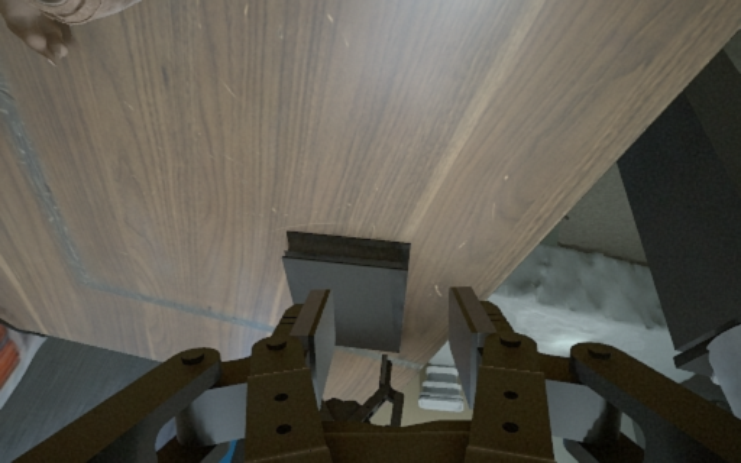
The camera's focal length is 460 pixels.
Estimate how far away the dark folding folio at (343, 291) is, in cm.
48.0
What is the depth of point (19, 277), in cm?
60.5
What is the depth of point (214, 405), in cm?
10.5
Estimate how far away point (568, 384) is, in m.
0.102
